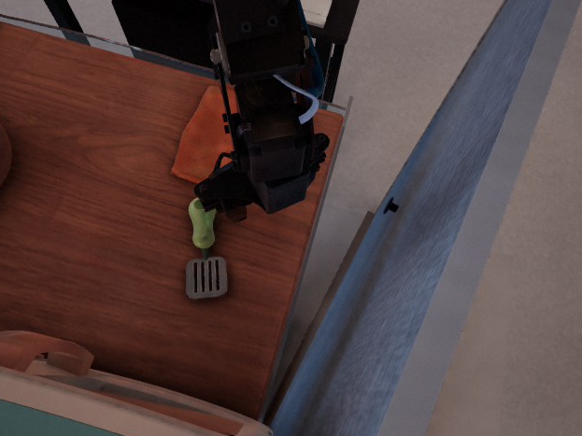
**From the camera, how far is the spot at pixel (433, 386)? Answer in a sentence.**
The spot at pixel (433, 386) sits about 159 mm away.

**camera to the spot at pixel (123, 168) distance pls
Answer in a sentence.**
The spot at pixel (123, 168) sits about 401 mm away.

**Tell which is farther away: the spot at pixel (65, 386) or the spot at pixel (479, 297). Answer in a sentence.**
I think the spot at pixel (479, 297).

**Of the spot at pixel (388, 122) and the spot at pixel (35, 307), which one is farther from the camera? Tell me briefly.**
Farther: the spot at pixel (388, 122)

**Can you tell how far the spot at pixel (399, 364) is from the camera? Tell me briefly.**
169 mm or so.

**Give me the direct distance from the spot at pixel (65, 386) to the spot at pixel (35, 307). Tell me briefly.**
~184 mm

